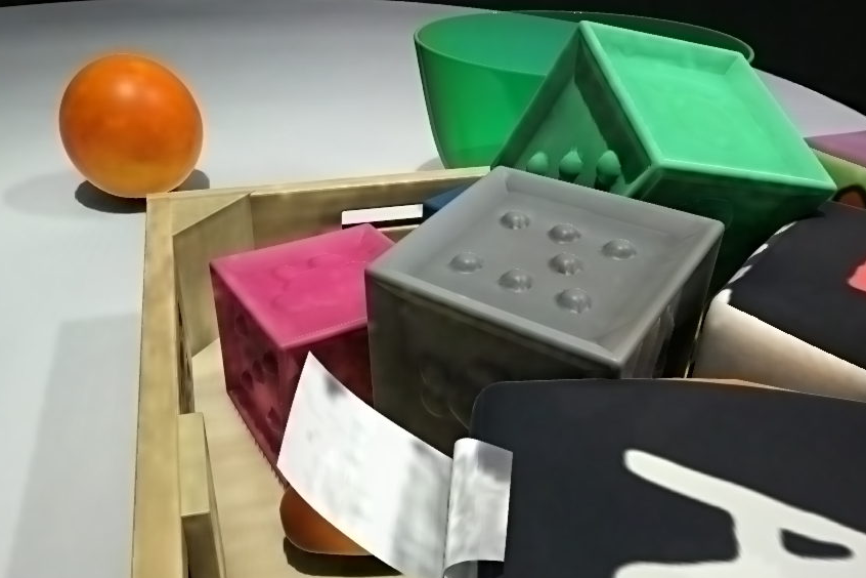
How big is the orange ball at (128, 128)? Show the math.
Physical size: about 6.9 cm
Endpoints: (82, 175), (179, 78)
Apparent size = sqrt((179 - 82)^2 + (175 - 78)^2) = 137 px
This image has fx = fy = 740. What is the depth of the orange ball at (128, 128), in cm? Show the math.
Distance from the camera = focal length * physical size / apparent size = 740 * 6.9 / 137 = 37.3 cm
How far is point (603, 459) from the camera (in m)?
0.102
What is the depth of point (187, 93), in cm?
37.6
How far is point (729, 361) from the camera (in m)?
0.147
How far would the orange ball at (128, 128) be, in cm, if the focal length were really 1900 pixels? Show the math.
Distance from the camera = focal length * physical size / apparent size = 1900 * 6.9 / 137 = 95.7 cm
